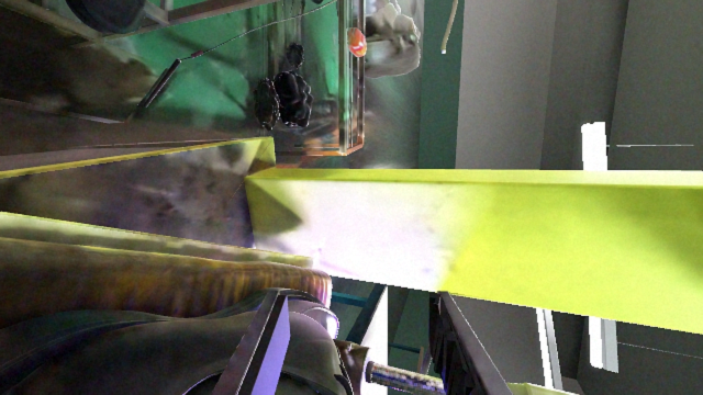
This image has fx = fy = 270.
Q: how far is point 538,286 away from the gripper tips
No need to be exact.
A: 14 inches
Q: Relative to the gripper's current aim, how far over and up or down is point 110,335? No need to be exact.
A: Left 4 inches; down 1 inch
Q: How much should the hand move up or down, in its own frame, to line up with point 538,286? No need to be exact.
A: Down 6 inches
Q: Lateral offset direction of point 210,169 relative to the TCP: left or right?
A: Left
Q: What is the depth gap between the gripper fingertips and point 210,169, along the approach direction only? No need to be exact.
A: 13 inches
